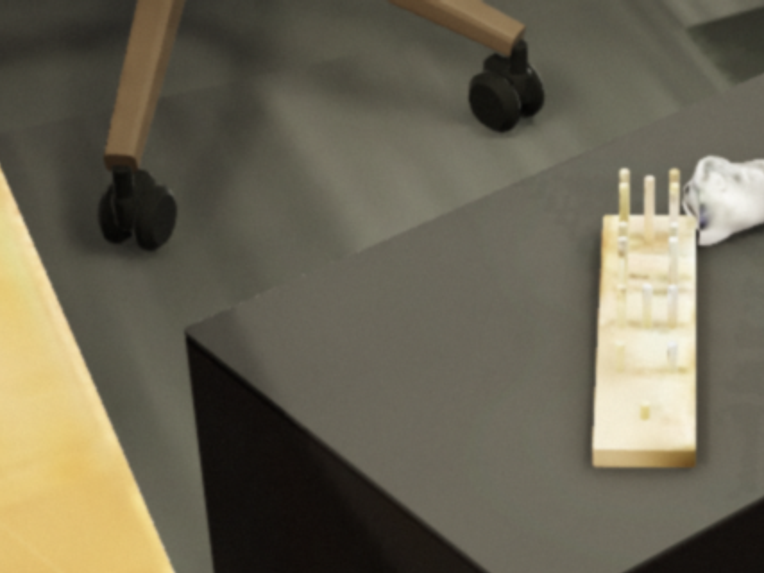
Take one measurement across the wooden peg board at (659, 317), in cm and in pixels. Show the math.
Real size ~ 5.3 cm
Opposite edges: (599, 317), (696, 317)
Apparent size = 696 - 599 = 97 px
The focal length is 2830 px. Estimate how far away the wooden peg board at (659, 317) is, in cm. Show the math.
Distance = focal length * real size / apparent size = 2830 * 5.3 / 97 = 154.6 cm
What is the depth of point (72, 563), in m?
1.066
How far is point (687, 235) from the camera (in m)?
1.622
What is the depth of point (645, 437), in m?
1.480
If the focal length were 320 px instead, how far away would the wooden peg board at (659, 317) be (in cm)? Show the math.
Distance = focal length * real size / apparent size = 320 * 5.3 / 97 = 17.5 cm
